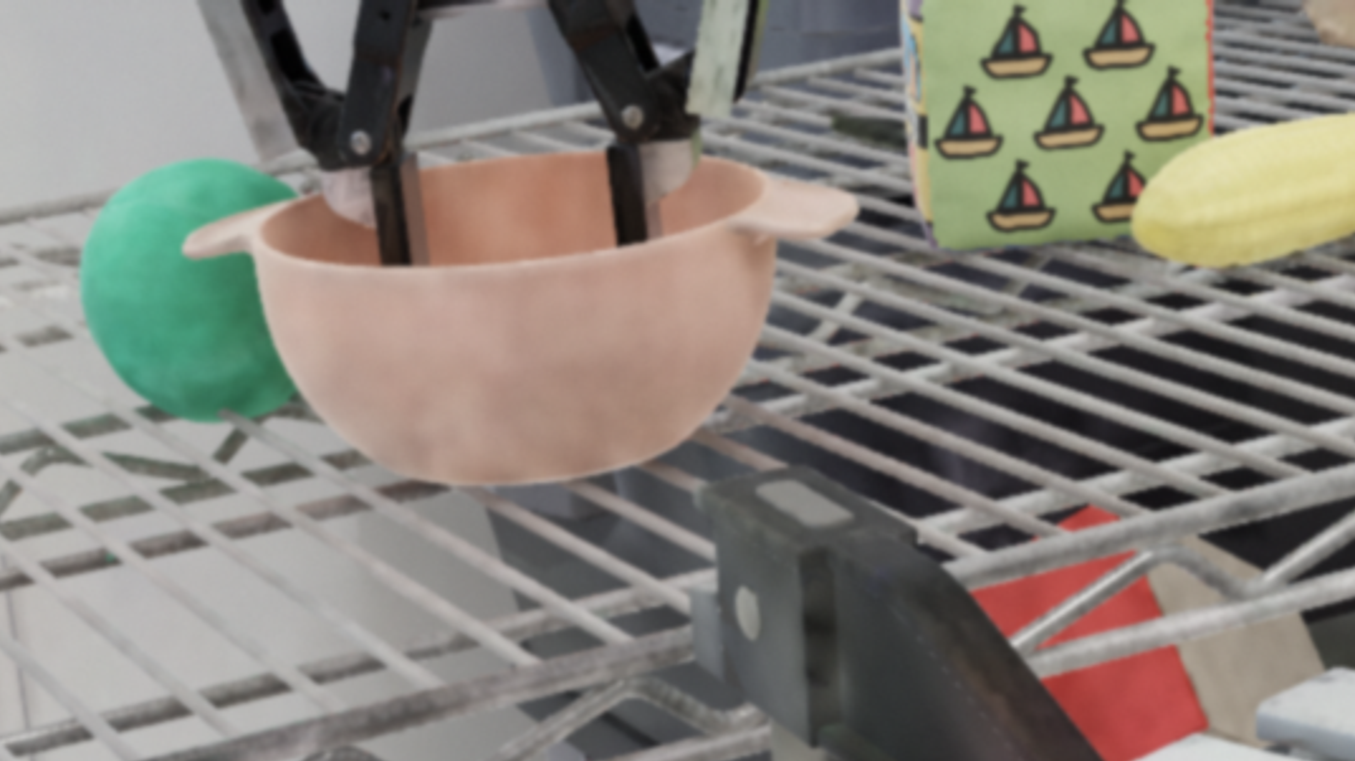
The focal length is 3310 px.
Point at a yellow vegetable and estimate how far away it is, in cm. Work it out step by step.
Location: (1280, 173)
Edges: (1245, 128), (1266, 259)
Size in pixels = √((1266 - 1245)² + (259 - 128)²) = 133 px
True size ≈ 3.5 cm
Depth = focal length · true size / size in pixels = 3310 · 3.5 / 133 = 87.1 cm
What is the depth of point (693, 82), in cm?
73.6
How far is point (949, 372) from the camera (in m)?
0.814
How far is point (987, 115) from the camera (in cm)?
89.6
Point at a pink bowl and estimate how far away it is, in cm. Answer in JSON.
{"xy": [542, 332], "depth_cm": 70.7}
